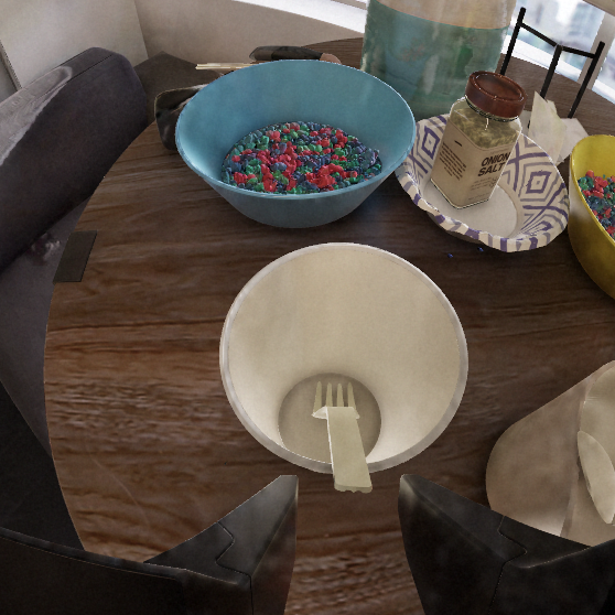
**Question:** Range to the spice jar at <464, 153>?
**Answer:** 28.3 cm

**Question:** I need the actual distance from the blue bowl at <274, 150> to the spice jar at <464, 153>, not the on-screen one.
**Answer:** 14.8 cm

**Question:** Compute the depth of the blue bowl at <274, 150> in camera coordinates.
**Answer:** 32.7 cm

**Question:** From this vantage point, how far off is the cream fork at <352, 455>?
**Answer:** 12.1 cm

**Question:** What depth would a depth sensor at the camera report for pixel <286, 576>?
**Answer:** 7.4 cm

